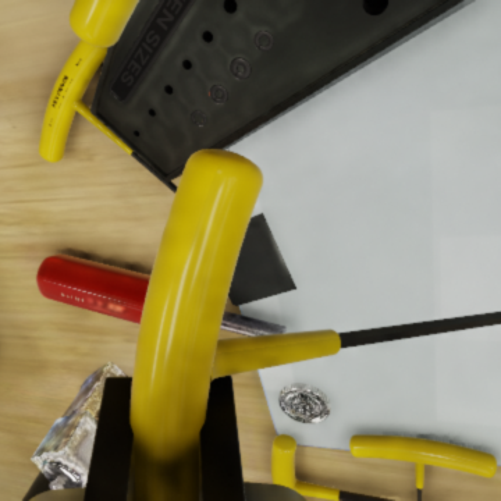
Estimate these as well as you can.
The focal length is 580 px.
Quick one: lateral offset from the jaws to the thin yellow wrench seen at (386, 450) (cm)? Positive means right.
13
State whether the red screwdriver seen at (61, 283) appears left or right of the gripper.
left
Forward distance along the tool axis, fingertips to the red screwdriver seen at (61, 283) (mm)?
196
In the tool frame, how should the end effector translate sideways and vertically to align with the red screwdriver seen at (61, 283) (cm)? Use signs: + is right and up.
(-7, -10)
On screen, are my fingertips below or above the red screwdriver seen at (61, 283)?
below
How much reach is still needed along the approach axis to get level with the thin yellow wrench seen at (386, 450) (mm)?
145
